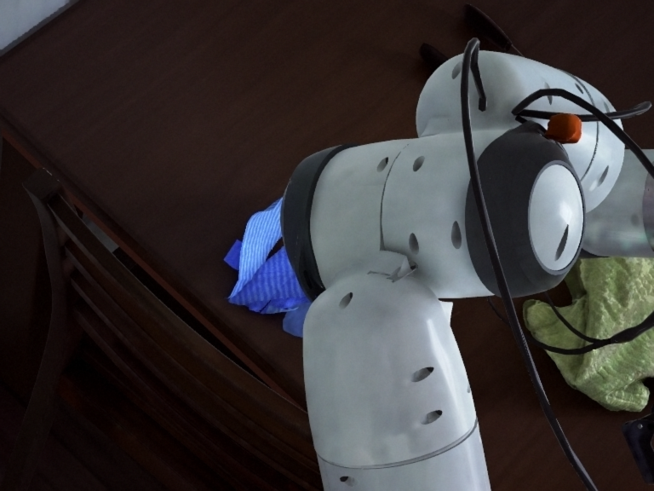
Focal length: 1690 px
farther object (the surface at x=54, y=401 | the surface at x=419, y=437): The surface at x=54, y=401
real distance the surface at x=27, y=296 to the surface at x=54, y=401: 17 cm
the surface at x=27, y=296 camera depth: 217 cm
